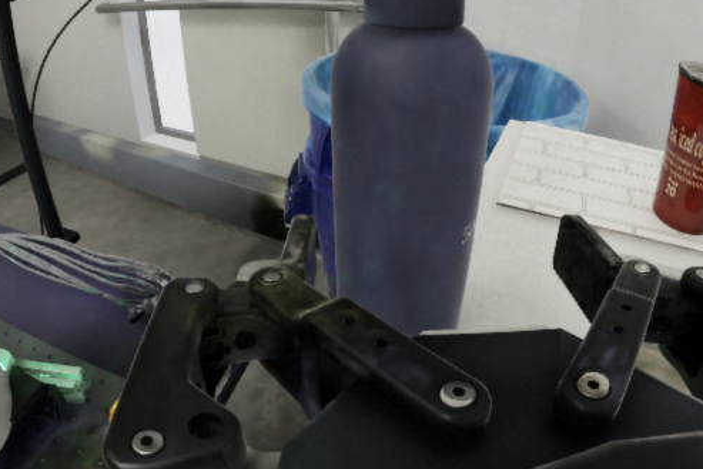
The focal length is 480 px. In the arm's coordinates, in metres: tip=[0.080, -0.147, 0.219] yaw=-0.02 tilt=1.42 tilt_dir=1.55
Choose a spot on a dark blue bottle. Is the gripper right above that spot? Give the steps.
Dark blue bottle: pixel (409, 272)
Spot straight below the gripper: (408, 421)
Offset right in the image ~ -0.003 m
Offset up in the image ~ 0.025 m
Image right, in the arm's axes = (cos(yaw), sin(yaw)) = (cos(-0.02), sin(-0.02)) = (1.000, -0.020)
Image up, in the arm's axes = (-sin(yaw), cos(yaw)) = (0.020, 1.000)
Move = offset right * image right + offset up * image up = -0.003 * (1.000, -0.020) + 0.025 * (0.020, 1.000) = (-0.003, 0.025) m
Target = tip + move = (0.080, -0.147) + (-0.003, 0.025) = (0.077, -0.122) m
Length of the move = sqrt((-0.003)**2 + 0.025**2) = 0.025 m
Lined up (within 0.02 m)? 0.025 >= 0.02, so no
